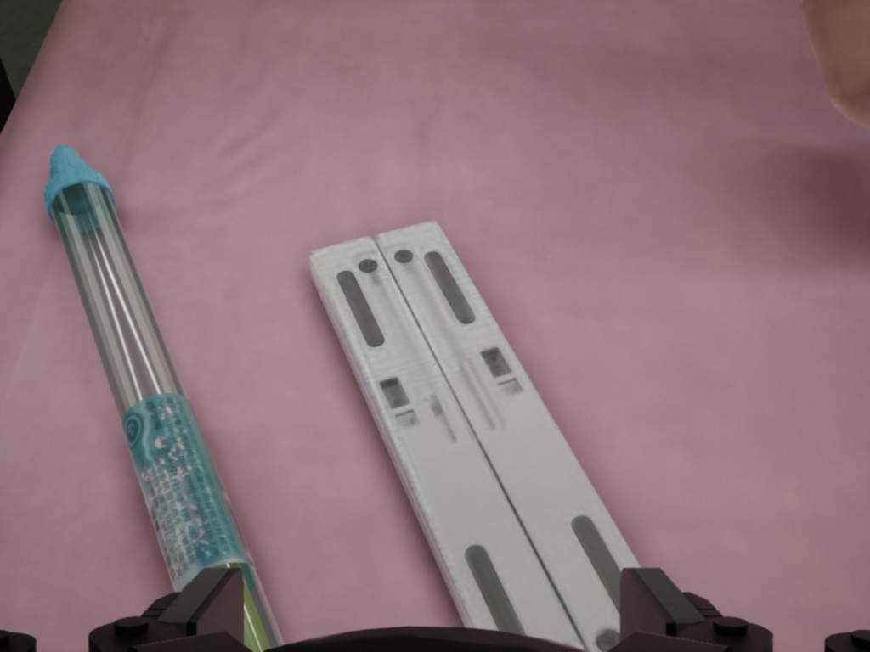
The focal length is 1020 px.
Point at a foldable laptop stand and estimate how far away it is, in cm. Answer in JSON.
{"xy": [528, 513], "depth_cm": 35.5}
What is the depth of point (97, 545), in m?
0.37
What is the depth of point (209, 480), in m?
0.35
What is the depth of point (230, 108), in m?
0.55
